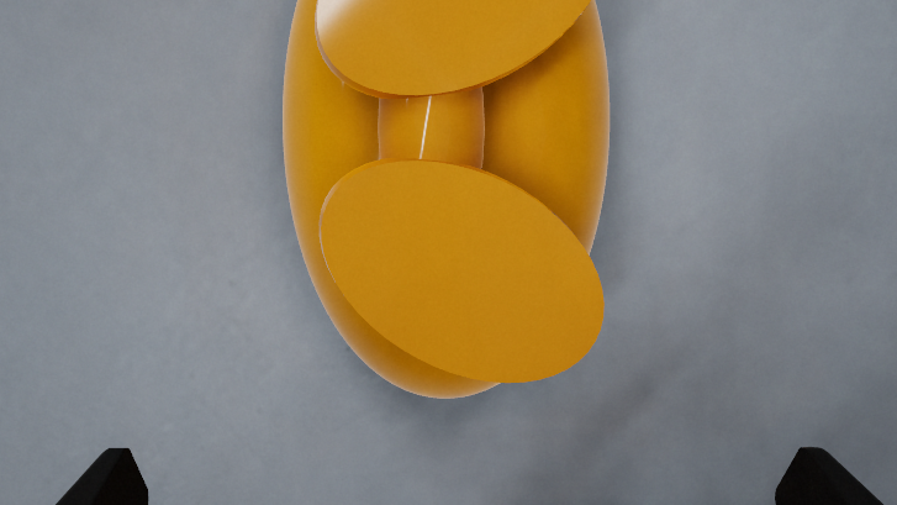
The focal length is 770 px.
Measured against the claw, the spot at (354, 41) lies left.
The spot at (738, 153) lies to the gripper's right.
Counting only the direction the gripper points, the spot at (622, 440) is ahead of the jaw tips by 5.6 cm.
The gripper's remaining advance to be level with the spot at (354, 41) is 5.6 cm.
